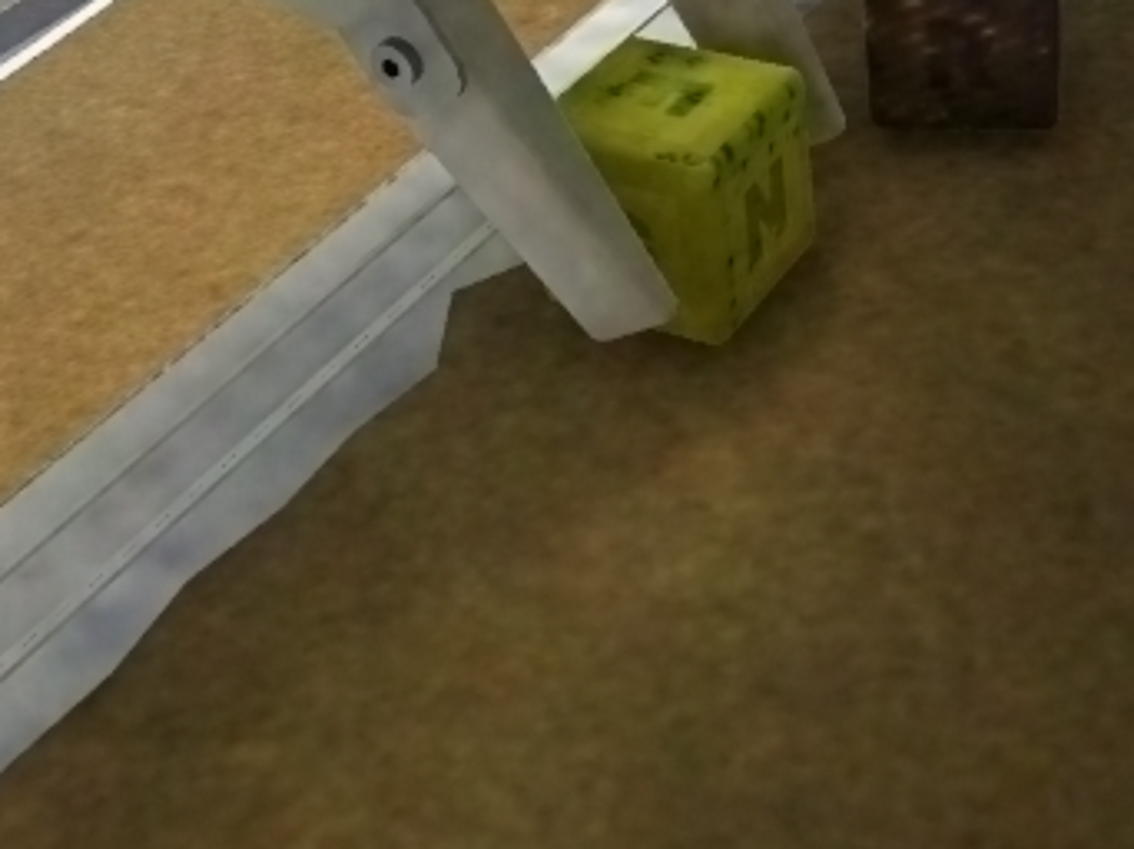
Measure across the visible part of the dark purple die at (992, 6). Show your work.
True span ~ 3.7 cm
Edge pixels: (862, 6), (1063, 6)
Apparent span = 1063 - 862 = 201 px
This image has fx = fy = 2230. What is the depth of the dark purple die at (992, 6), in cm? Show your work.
Distance from the camera = focal length * true span / apparent span = 2230 * 3.7 / 201 = 41.0 cm
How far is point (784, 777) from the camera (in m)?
0.295
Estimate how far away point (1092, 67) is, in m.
0.444
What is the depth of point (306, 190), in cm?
88.9
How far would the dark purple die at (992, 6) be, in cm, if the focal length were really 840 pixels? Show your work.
Distance from the camera = focal length * true span / apparent span = 840 * 3.7 / 201 = 15.5 cm
